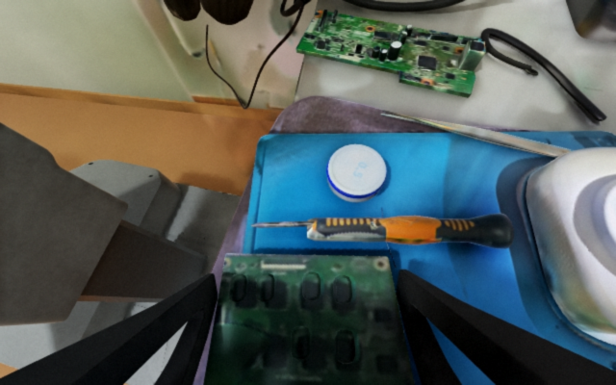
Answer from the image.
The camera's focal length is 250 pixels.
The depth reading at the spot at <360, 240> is 13 centimetres.
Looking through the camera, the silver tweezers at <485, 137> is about 16 centimetres away.
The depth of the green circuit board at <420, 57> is 20 centimetres.
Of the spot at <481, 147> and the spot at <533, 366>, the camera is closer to the spot at <533, 366>.
